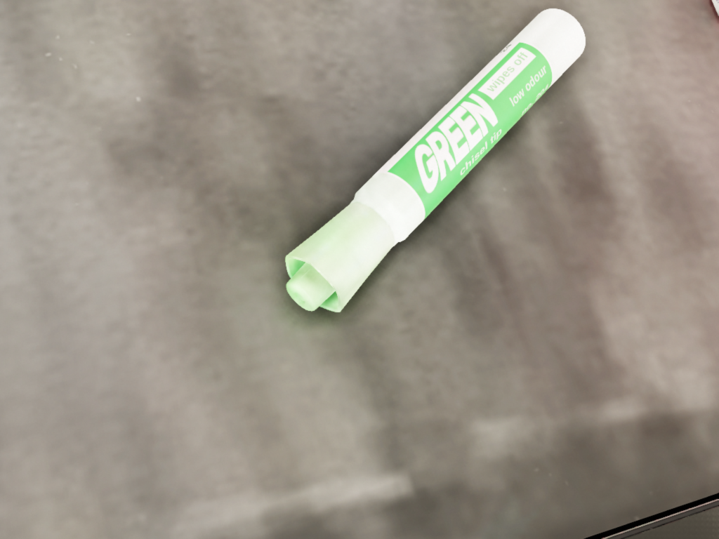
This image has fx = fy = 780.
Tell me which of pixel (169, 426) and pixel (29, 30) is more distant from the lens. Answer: pixel (29, 30)
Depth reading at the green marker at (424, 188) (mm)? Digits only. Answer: 203
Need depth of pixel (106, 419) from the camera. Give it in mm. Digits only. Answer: 182
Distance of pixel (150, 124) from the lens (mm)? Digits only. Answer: 215
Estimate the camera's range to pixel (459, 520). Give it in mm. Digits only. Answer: 188
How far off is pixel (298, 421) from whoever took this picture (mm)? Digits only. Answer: 190
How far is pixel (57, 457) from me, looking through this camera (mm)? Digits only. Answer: 177
